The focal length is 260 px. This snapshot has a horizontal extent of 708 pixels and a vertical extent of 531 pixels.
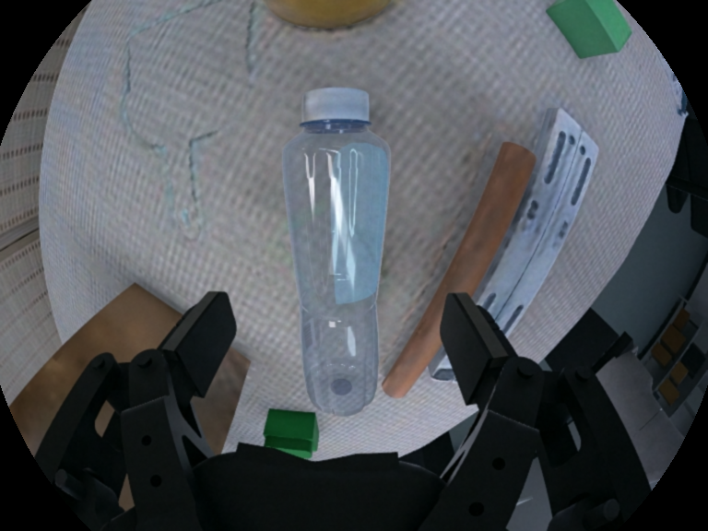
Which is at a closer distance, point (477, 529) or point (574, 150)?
point (477, 529)

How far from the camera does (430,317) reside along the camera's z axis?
0.641 feet

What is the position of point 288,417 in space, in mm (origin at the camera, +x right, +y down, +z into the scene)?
(-83, 191, 278)

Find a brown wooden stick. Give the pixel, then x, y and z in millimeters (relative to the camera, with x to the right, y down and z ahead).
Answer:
[513,166], at (105, -65, 138)

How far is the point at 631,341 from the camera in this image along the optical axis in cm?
24.1

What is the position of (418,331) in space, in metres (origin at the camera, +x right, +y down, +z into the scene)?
(0.054, 0.055, 0.205)

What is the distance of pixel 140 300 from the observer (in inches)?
7.63

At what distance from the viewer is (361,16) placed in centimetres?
11.0

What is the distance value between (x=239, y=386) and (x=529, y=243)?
0.285 meters

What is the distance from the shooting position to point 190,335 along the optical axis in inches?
2.59

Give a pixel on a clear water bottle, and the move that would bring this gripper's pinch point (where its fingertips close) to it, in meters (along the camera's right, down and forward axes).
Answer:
(341,253), offset (0.001, -0.022, 0.026)

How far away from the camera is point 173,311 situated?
214mm

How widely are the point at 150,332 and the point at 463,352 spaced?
9.65 inches

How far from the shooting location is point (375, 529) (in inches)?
0.96

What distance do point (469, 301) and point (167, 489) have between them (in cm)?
9.6

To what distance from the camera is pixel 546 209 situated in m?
0.161

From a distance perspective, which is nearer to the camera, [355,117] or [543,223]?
[355,117]

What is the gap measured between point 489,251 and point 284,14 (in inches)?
8.38

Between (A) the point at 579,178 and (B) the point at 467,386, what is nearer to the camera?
(B) the point at 467,386
